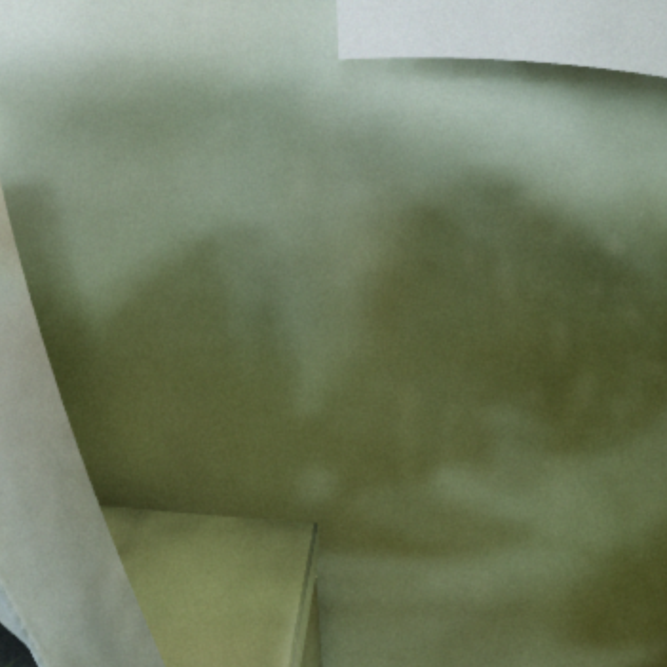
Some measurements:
Kindly provide the distance between the spot at (151, 622) and the spot at (466, 162). Measure in cm. Just the number.
33.6

What's the camera depth reading for the spot at (367, 432)? Measure in cm. Just the number.
38.3

What depth would a depth sensor at the camera report for the spot at (151, 622)? Measure in cm. Just the number.
33.4

Taking depth into account, what's the distance between the spot at (173, 303) and the spot at (109, 373)? Measure in cm. Just the number.
7.6

How distant is the spot at (57, 365) from the spot at (419, 284)? Measure in cm. Just the number.
25.4

Find how much deeper the spot at (109, 373) is than the spot at (466, 162) in this image. Measure in cm. Just the number.
8.1

the depth at the spot at (57, 365)? Measure in cm. Just the number.
38.6

